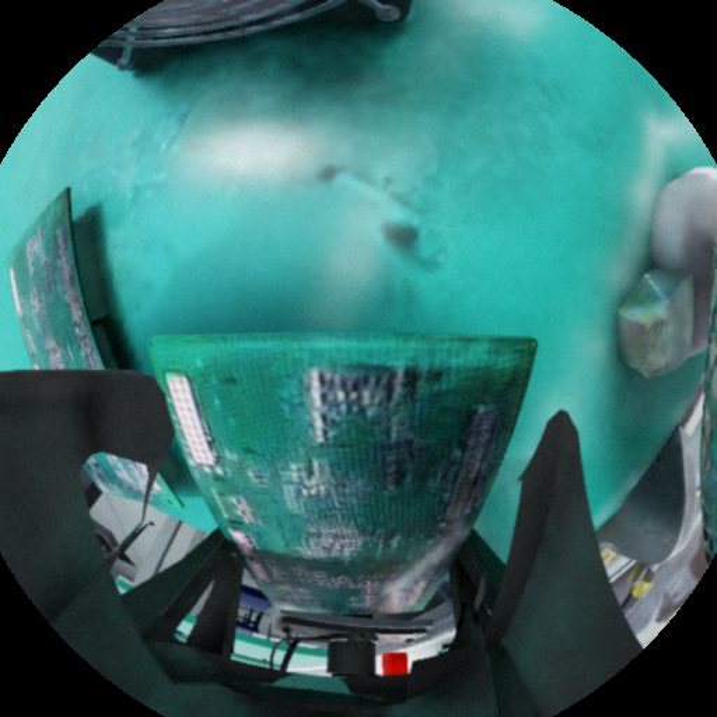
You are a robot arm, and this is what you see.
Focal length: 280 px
The range from the camera to the surface at (385, 322) is 4 inches.
The actual distance between the green circuit board seen at (343, 451) and the surface at (581, 296) is close to 4 inches.
The camera is separated from the surface at (265, 493) by 3 inches.
The range from the camera to the surface at (581, 296) is 3 inches.
Comparing the surface at (154, 308) and the green circuit board seen at (343, 451), the more distant object is the surface at (154, 308).
As the crow flies, the surface at (363, 164) to the surface at (154, 308) is 4 inches.
Comparing how far the surface at (640, 460) and the surface at (363, 164) are from the camera, the nearer is the surface at (363, 164).
